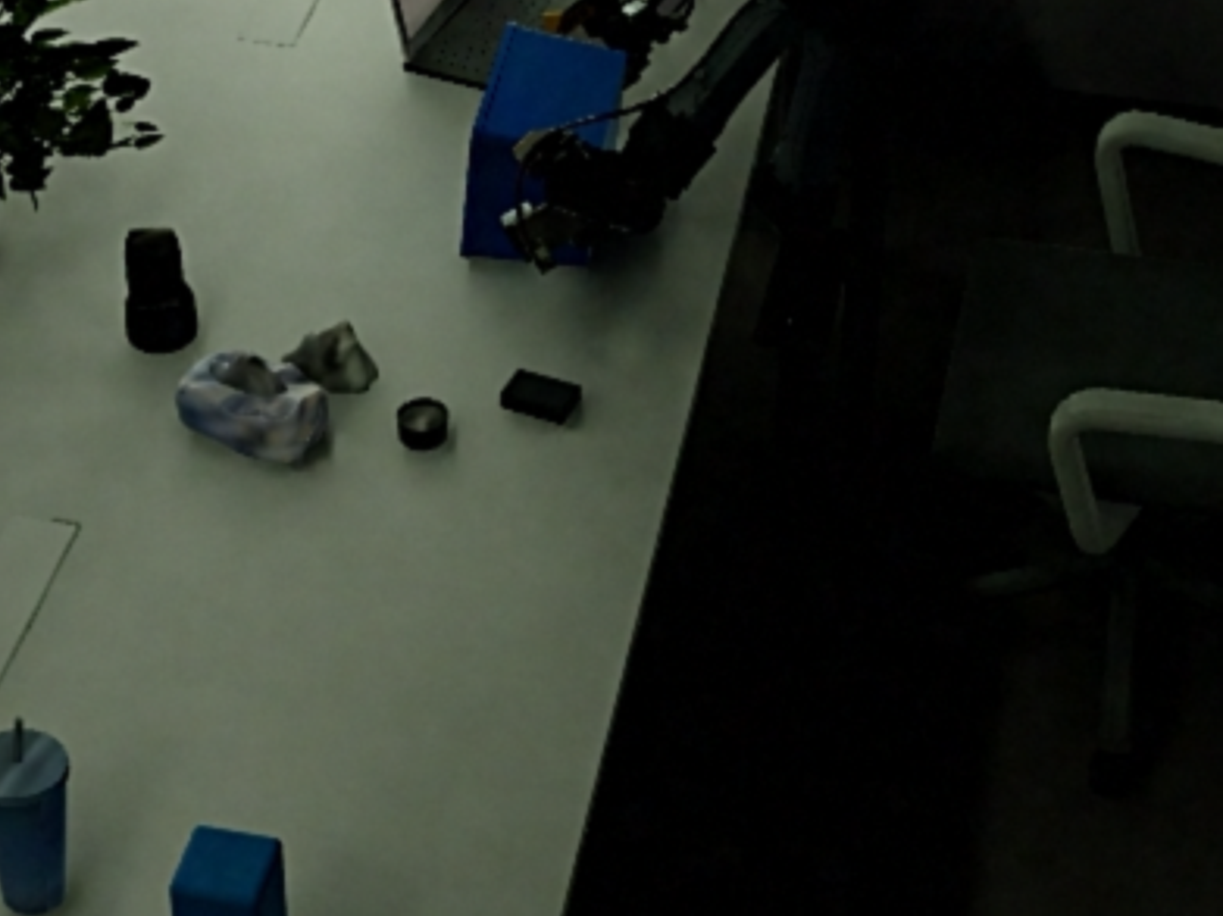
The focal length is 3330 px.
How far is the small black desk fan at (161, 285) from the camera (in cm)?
380.2
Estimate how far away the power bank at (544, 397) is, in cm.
364.1
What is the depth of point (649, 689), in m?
4.301
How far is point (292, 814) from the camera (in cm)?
311.2
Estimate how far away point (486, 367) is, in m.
3.654
